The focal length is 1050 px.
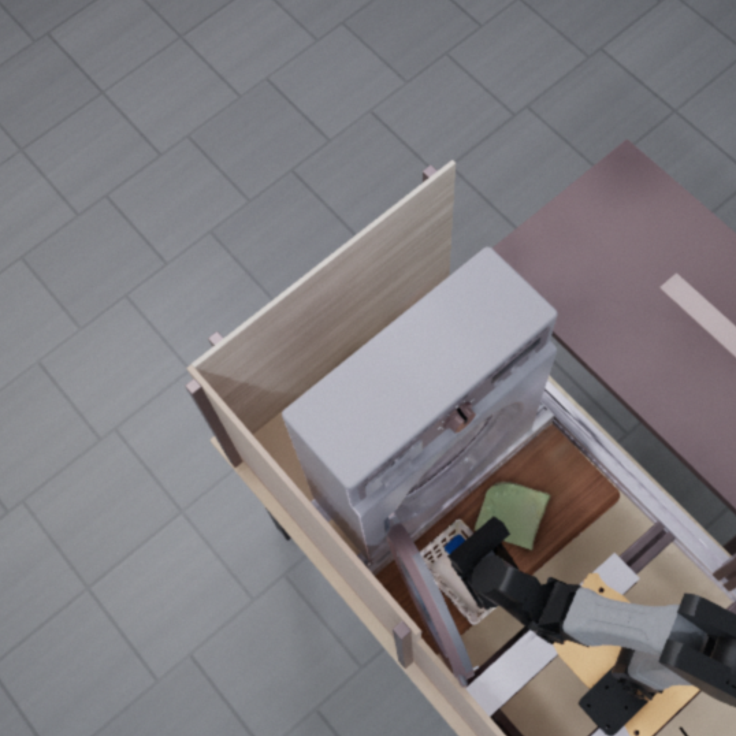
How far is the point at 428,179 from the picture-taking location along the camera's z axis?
174.2 centimetres

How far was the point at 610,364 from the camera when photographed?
2048mm

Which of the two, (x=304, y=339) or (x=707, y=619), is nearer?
(x=707, y=619)

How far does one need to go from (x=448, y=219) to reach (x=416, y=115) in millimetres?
1337

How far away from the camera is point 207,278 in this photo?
2988mm

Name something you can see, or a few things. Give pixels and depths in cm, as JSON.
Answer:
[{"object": "washing machine soap drawer", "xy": [406, 461], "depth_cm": 141.5}, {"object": "washing machine door", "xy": [416, 577], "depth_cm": 145.2}]

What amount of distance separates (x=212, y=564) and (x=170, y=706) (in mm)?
361

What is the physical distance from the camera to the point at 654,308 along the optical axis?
208.8cm

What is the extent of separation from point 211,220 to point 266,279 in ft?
0.839

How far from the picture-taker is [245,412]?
1.920 metres

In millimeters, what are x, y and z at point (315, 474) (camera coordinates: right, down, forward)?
(-77, 155, 1531)

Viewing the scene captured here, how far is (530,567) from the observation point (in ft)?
5.844

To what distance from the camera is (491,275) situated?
1.455 metres

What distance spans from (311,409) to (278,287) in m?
1.606

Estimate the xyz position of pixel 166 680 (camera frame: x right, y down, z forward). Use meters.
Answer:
(-0.500, 0.774, 2.581)

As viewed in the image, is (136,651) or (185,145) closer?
(136,651)

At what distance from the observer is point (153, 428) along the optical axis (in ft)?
9.277

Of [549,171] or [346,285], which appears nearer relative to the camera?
[346,285]
